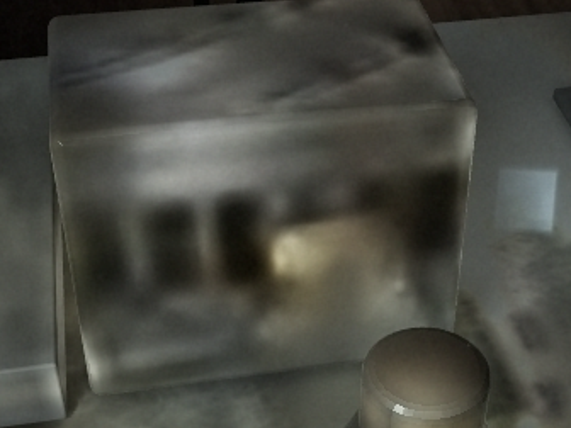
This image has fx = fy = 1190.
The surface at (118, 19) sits 59.8 centimetres from the camera.
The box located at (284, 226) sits 55.7 centimetres from the camera.
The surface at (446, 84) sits 54.6 centimetres from the camera.
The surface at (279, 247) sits 56.4 centimetres from the camera.
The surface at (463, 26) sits 91.0 centimetres from the camera.
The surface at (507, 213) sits 72.5 centimetres from the camera.
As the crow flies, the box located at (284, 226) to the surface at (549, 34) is 42.3 centimetres.
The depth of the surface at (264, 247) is 56.3 centimetres.
